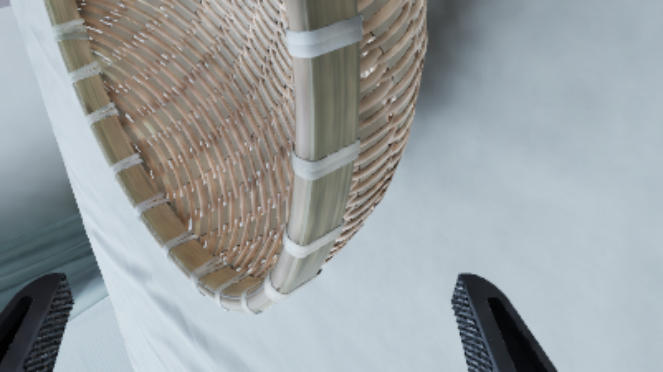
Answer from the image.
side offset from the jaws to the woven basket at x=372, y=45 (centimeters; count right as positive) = 2.8
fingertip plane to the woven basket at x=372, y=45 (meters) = 0.055
